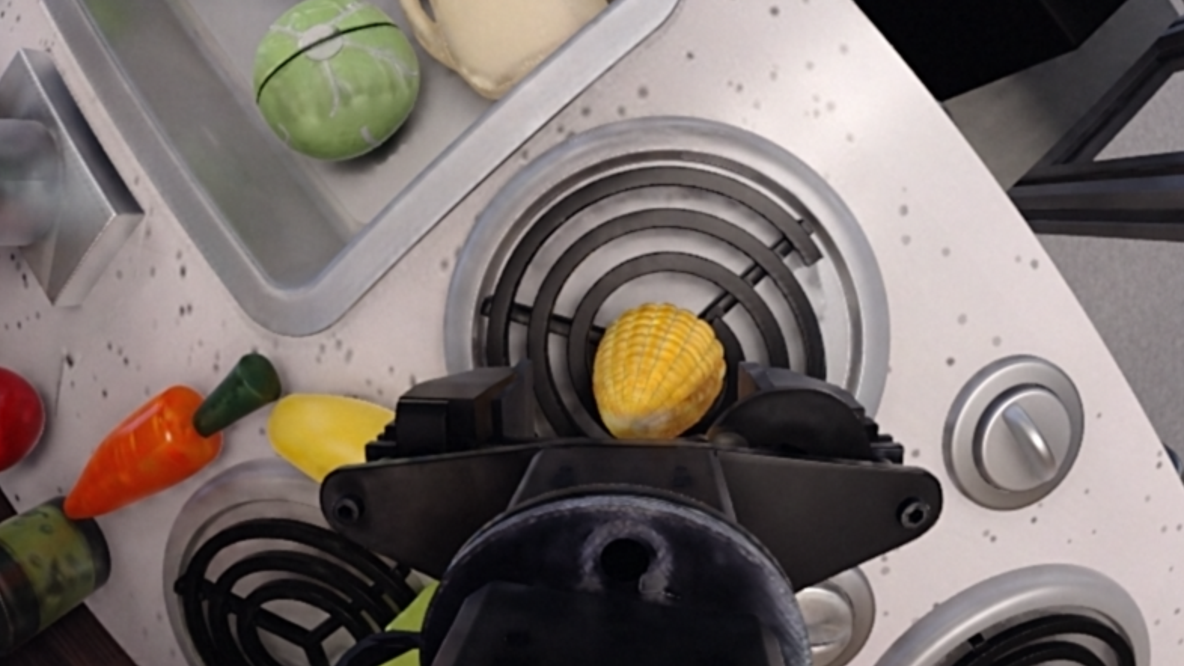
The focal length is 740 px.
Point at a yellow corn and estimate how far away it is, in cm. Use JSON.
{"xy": [640, 386], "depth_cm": 17.5}
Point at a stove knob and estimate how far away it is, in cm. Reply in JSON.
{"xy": [1010, 451], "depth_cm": 21.8}
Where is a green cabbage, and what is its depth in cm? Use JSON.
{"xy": [338, 68], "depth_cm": 22.3}
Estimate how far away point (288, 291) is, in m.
0.221
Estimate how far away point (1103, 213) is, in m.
0.452
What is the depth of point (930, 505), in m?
0.111
